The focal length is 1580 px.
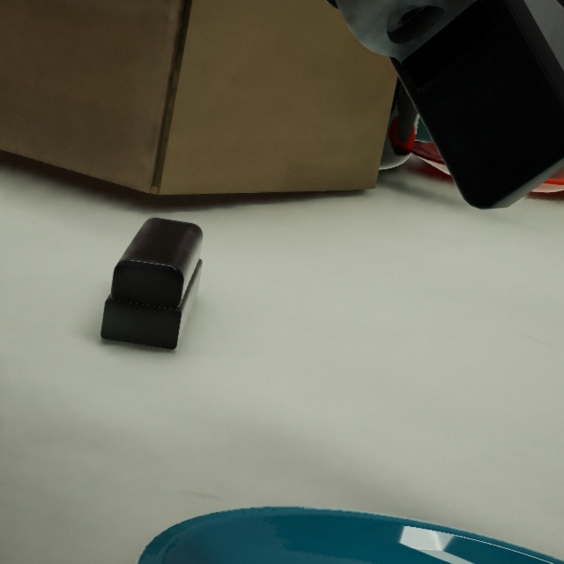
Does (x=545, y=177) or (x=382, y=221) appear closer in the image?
(x=545, y=177)

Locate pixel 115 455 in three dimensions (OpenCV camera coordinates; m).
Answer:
(-0.034, 0.036, 0.325)

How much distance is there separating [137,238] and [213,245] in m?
0.112

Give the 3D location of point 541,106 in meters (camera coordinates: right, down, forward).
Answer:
(0.038, -0.025, 0.228)

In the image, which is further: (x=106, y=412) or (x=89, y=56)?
(x=89, y=56)

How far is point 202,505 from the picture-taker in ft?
1.003

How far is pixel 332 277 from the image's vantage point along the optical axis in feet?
1.720

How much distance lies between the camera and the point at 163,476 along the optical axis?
1.043 feet

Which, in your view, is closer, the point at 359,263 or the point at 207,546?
the point at 207,546

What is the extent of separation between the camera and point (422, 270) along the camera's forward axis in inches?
21.97

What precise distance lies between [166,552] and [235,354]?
173 mm

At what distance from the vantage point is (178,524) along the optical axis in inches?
10.12

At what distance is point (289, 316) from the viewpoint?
462 millimetres

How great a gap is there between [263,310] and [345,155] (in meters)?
0.224

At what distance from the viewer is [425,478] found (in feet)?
1.120

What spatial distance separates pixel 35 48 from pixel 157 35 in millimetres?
60

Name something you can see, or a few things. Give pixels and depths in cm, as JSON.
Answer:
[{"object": "small black block", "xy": [143, 275], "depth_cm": 40.4}]

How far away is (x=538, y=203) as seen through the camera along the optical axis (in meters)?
0.755
